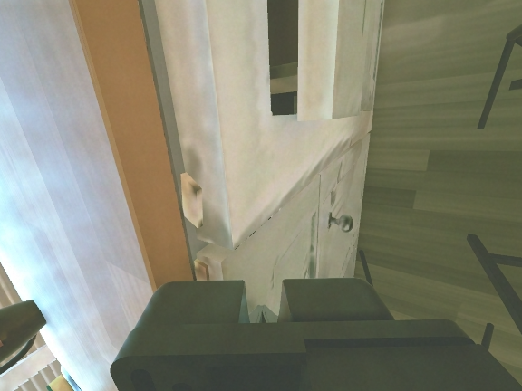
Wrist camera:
[INFO] gripper lateral delta to the point at (352,1): 50 mm right
[INFO] TCP to the point at (352,1) along tool axis: 44 mm
[INFO] offset to the point at (256,130), gripper frame: 3 mm left; 118 mm up; 12 mm forward
[INFO] alignment offset from the gripper axis to the point at (246,80): 8 mm left; 142 mm up
[INFO] axial distance tip to the point at (246,80): 8 mm
